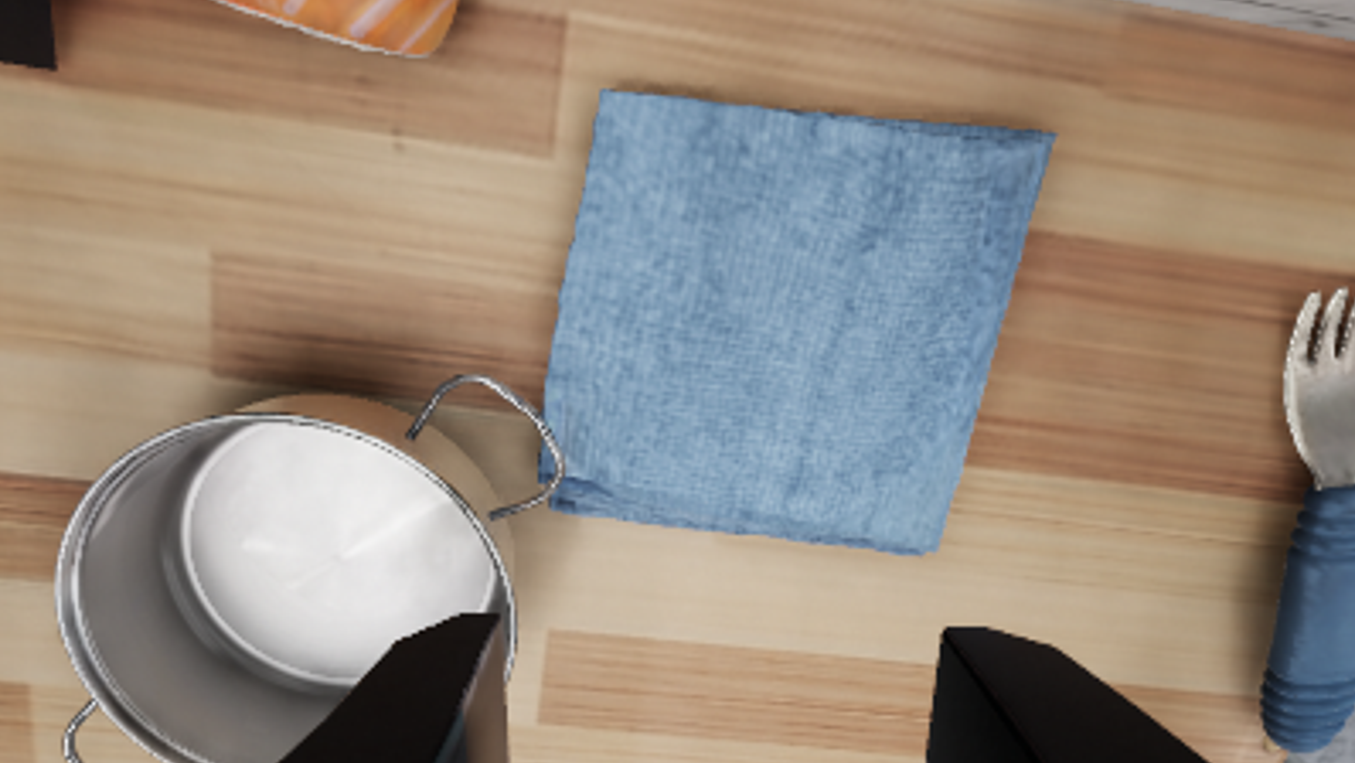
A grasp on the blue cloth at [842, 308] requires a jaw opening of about 10cm.
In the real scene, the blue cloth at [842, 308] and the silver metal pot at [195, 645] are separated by 18cm, point to point.
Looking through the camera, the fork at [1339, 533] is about 18cm away.
